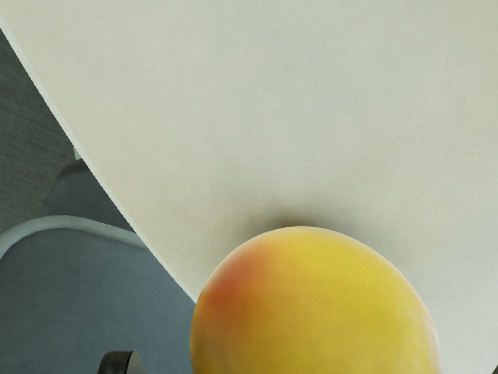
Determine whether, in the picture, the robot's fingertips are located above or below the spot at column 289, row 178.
Below
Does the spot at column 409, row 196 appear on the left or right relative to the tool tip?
Right
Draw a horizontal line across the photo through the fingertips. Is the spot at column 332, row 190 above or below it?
Above
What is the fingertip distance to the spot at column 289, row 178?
~39 mm
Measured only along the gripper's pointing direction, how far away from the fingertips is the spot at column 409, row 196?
~20 mm
